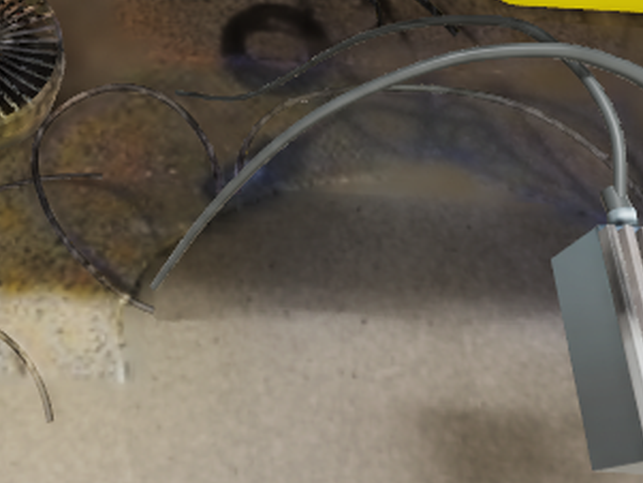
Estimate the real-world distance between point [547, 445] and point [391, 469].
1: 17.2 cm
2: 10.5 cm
1
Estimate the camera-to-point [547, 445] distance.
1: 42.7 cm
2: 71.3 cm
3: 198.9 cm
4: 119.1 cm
2
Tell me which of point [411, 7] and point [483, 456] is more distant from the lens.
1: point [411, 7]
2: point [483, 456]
1
